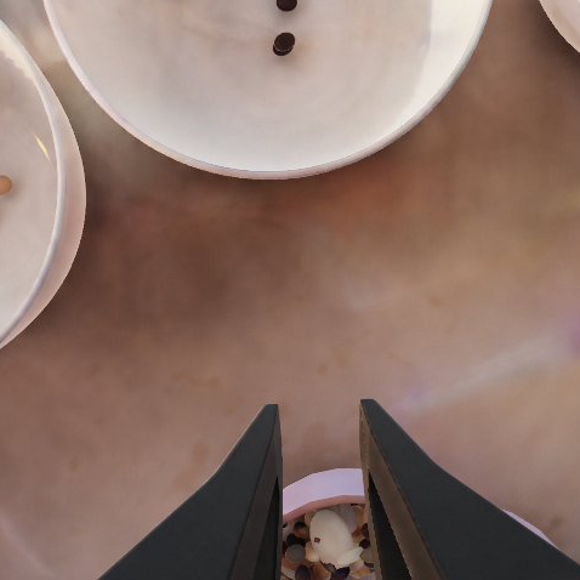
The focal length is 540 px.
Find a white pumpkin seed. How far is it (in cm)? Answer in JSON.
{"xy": [333, 527], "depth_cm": 17.5}
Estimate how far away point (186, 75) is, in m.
0.187
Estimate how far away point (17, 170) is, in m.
0.191
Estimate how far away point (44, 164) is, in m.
0.190
